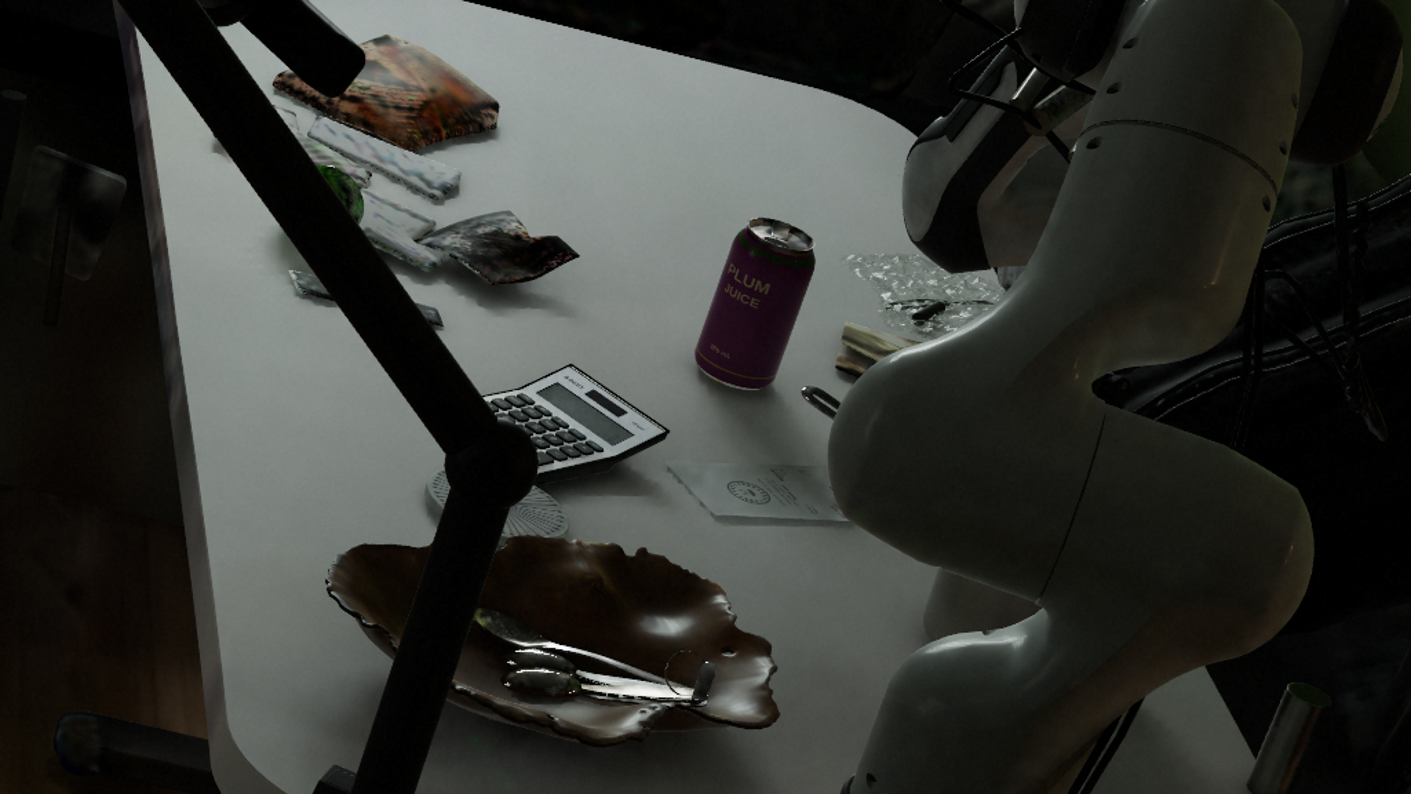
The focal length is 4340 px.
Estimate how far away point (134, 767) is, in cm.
396.9
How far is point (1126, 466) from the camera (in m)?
2.193
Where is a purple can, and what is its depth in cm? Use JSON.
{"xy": [781, 273], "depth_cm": 329.1}
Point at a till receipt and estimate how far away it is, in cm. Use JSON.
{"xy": [719, 481], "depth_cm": 316.3}
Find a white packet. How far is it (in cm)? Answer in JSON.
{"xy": [429, 181], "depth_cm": 350.8}
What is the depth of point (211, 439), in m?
2.962
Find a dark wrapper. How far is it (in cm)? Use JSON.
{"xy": [511, 247], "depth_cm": 338.9}
